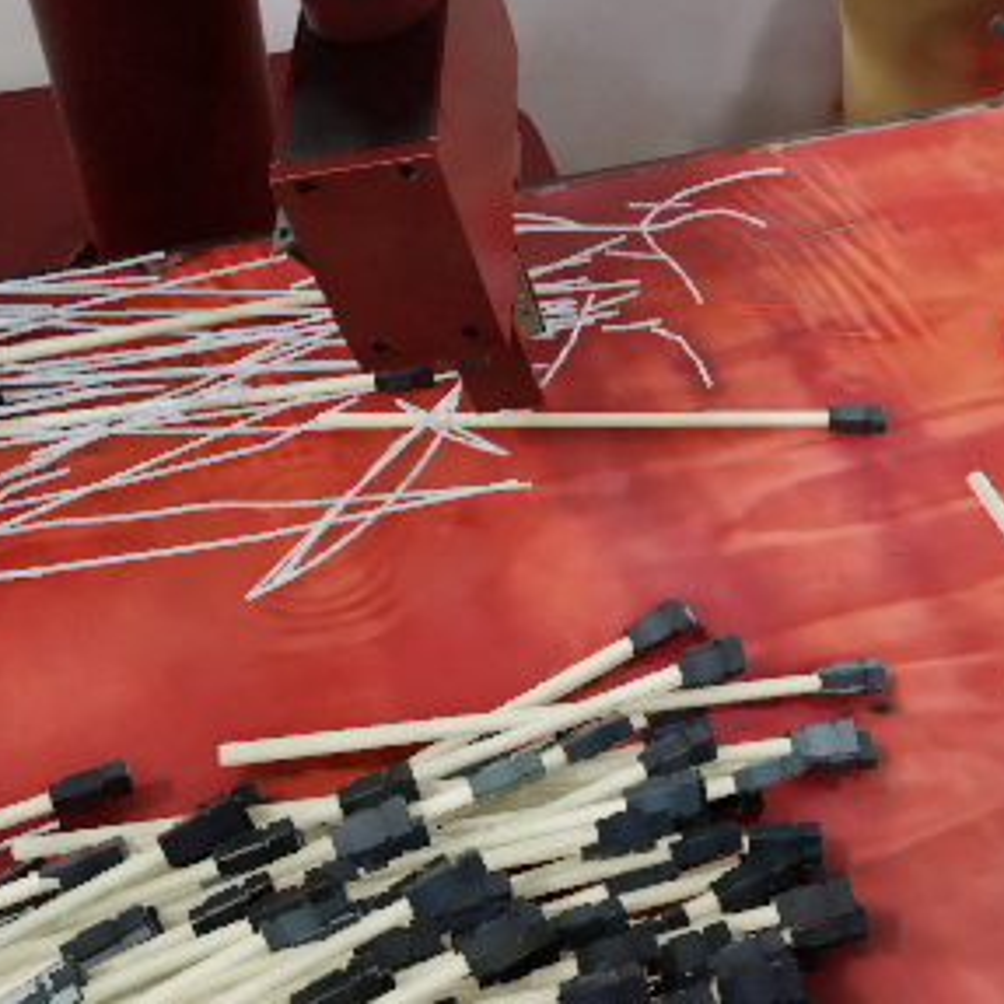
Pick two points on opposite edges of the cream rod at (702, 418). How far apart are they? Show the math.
Actual span: about 15.6 cm
Edge pixels: (452, 418), (885, 418)
Span in the image = 885 - 452 = 433 px
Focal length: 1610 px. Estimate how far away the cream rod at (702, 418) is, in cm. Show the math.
Depth = focal length * actual span / span in the image = 1610 * 15.6 / 433 = 58.0 cm
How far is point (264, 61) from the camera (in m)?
1.005
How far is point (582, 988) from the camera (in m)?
0.380
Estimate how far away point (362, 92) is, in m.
0.416
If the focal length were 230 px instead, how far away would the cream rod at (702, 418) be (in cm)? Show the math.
Depth = focal length * actual span / span in the image = 230 * 15.6 / 433 = 8.3 cm
